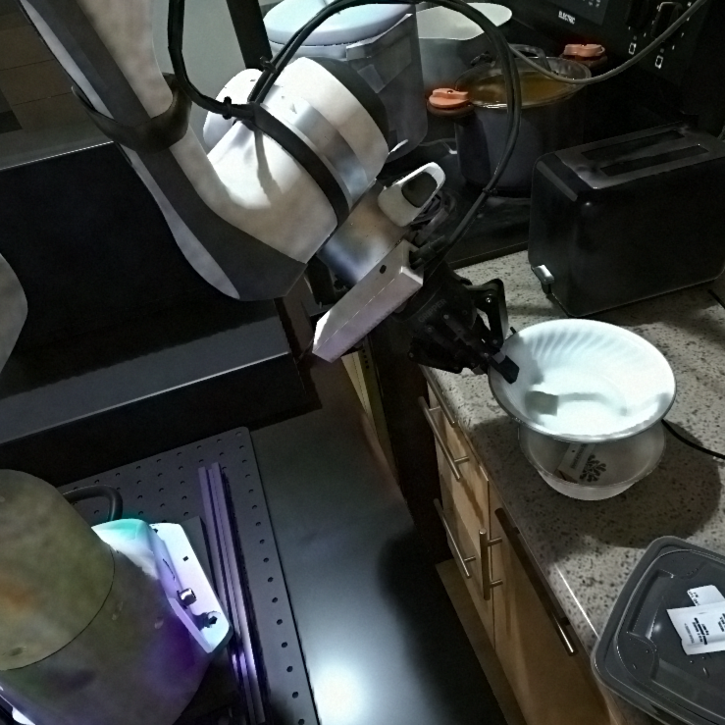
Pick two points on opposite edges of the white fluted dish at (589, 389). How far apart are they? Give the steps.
True size ≈ 18.1 cm
Opposite edges: (488, 381), (675, 381)
Size in pixels = 675 - 488 = 187 px
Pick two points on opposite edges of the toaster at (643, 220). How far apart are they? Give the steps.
True size ≈ 22.5 cm
Opposite edges: (623, 135), (662, 297)
Size in pixels = √((662 - 623)² + (297 - 135)²) = 167 px
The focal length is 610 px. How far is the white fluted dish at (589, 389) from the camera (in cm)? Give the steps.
Depth = focal length × true size / size in pixels = 610 × 18.1 / 187 = 59.0 cm
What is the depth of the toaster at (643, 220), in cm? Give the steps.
Depth = focal length × true size / size in pixels = 610 × 22.5 / 167 = 82.2 cm
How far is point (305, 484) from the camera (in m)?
0.725
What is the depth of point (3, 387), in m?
0.771
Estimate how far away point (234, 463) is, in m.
0.744
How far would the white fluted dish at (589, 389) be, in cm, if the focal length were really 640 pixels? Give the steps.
Depth = focal length × true size / size in pixels = 640 × 18.1 / 187 = 61.9 cm
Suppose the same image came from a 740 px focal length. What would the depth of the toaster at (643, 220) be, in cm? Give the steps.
Depth = focal length × true size / size in pixels = 740 × 22.5 / 167 = 99.7 cm
